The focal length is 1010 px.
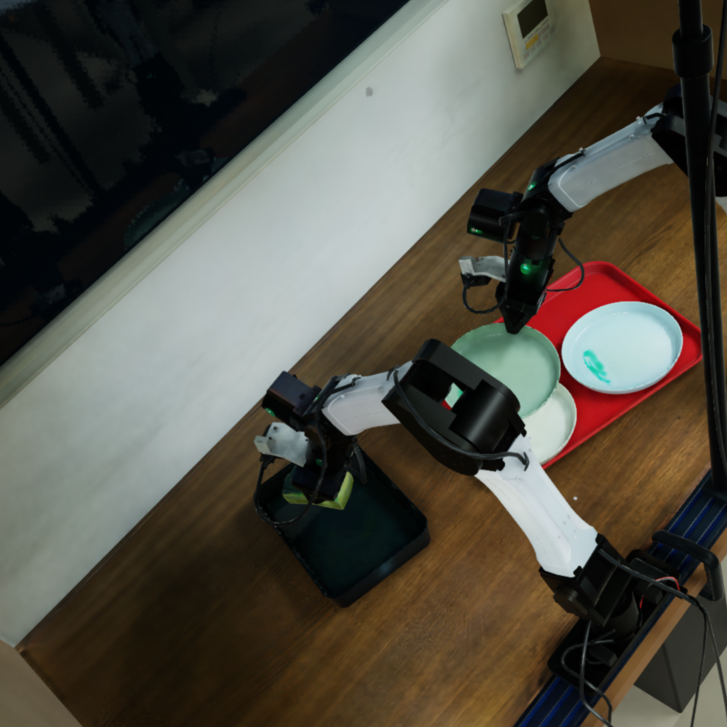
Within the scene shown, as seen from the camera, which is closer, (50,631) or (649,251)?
(50,631)

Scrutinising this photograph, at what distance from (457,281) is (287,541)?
588 millimetres

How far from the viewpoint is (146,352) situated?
1.584 meters

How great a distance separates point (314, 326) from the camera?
5.991 ft

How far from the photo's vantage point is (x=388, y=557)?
147.7 centimetres

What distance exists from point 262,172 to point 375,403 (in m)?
0.619

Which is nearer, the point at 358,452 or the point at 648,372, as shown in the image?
the point at 358,452

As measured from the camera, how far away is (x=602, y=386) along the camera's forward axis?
1.557 meters

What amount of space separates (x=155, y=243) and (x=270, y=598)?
569 mm

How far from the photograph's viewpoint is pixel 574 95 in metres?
2.080

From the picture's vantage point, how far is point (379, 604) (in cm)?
144.0

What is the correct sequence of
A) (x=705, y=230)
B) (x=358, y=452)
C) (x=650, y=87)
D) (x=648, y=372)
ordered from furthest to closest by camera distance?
1. (x=650, y=87)
2. (x=648, y=372)
3. (x=358, y=452)
4. (x=705, y=230)

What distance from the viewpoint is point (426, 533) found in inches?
57.10

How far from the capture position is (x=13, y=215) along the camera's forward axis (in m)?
1.391

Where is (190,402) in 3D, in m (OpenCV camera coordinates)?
(-0.289, 0.064, 1.683)

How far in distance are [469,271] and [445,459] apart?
0.503m

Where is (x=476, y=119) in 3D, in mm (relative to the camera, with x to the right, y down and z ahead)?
(216, -466, 1935)

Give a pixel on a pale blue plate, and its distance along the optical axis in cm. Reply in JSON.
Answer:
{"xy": [615, 363], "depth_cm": 157.8}

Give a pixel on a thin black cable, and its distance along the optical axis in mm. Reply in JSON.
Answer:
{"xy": [711, 130], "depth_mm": 927}
